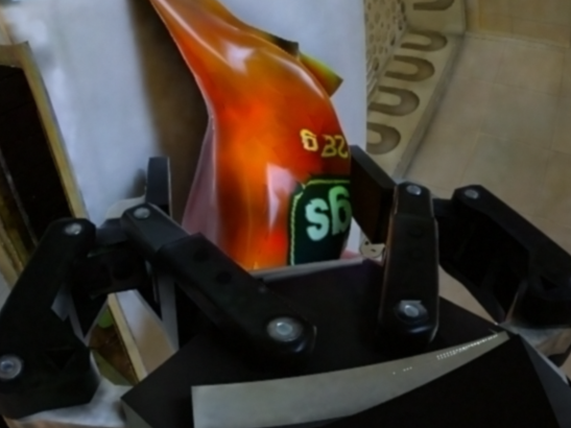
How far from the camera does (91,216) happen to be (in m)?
0.147

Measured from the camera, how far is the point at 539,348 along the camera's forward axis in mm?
92

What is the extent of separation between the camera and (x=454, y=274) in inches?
5.44

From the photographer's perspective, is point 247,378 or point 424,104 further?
point 424,104

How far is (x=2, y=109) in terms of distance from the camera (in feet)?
0.811

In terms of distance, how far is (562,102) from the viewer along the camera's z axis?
586 mm

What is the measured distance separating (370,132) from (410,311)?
0.585 m

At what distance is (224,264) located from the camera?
93mm

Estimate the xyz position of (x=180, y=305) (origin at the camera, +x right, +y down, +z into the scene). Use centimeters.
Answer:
(-2.4, 2.2, 10.0)

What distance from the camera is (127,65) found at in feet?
0.449

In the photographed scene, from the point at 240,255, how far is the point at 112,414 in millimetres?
73

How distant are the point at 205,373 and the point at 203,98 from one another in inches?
4.75

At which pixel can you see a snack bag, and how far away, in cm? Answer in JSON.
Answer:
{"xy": [290, 174], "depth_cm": 14.9}

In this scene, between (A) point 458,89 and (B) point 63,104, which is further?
(A) point 458,89

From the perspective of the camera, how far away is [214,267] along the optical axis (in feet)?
0.300

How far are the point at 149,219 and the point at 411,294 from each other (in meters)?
0.068

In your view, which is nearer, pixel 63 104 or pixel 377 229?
pixel 63 104

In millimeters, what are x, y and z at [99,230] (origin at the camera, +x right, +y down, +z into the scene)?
(-50, 5, 114)
